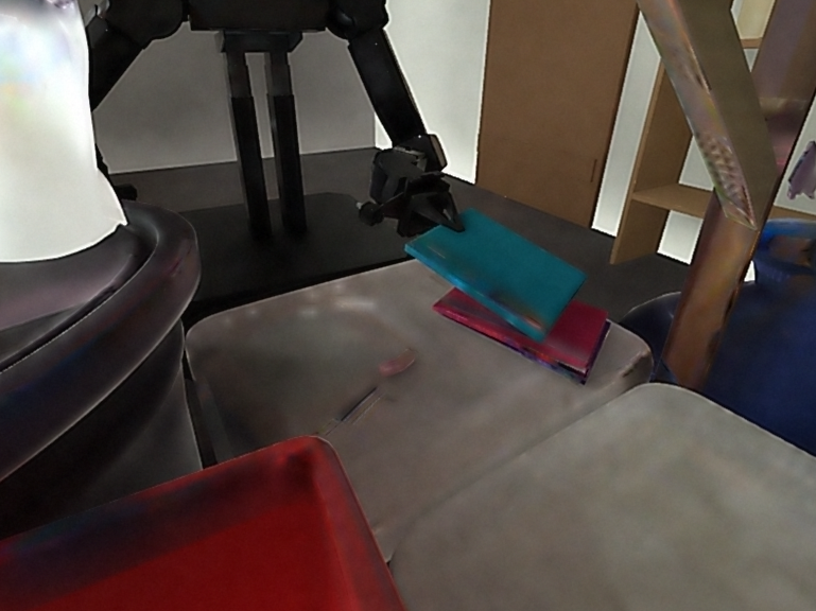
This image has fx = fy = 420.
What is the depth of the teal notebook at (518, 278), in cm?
56.5
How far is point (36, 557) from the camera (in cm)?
17.8
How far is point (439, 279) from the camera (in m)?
0.728
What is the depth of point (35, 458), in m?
0.234
